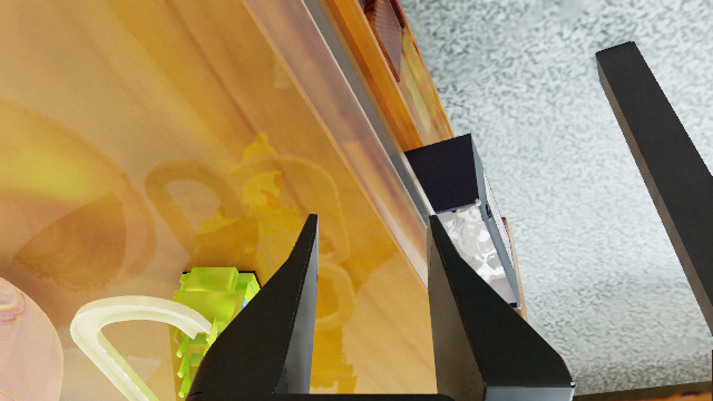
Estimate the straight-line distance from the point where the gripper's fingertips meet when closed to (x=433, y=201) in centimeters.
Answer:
30.5

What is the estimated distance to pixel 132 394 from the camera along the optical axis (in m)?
0.360

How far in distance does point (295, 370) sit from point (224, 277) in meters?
0.218

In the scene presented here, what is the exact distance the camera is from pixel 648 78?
26.83 inches

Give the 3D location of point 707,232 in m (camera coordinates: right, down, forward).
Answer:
(0.345, 0.031, 0.510)

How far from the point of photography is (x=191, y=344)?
0.325 meters

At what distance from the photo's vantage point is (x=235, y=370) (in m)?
0.120

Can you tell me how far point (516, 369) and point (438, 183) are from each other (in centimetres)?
38.9

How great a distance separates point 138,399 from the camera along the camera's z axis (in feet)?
1.205

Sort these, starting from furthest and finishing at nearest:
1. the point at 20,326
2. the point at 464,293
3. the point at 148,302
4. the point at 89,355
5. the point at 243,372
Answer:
the point at 20,326 > the point at 89,355 > the point at 148,302 > the point at 464,293 > the point at 243,372

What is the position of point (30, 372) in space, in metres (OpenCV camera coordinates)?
(-0.217, 0.114, 0.346)

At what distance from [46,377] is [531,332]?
361 mm

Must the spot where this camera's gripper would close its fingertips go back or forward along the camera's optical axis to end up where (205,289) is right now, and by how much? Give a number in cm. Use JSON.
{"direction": "forward", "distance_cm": 15.1}

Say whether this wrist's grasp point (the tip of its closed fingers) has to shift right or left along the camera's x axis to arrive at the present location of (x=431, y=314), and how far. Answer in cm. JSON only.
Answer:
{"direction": "right", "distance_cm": 1.9}

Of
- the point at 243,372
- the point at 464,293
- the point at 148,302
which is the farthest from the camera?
the point at 148,302

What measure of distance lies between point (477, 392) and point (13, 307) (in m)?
0.349

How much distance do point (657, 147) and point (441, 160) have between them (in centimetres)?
27.7

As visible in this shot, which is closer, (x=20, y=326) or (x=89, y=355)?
(x=89, y=355)

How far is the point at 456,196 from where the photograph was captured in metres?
0.480

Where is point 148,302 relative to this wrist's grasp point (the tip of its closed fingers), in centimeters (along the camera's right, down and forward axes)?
(-12.1, 4.0, 9.7)

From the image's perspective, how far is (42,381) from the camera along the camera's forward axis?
0.358m

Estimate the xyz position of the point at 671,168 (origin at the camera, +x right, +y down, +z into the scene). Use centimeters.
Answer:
(34.9, -3.5, 57.6)

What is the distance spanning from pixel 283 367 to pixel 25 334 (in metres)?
0.312

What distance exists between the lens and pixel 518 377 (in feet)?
0.383

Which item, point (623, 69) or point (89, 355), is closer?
point (89, 355)

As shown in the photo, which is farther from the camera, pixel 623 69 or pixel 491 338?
pixel 623 69

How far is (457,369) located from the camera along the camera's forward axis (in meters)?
0.141
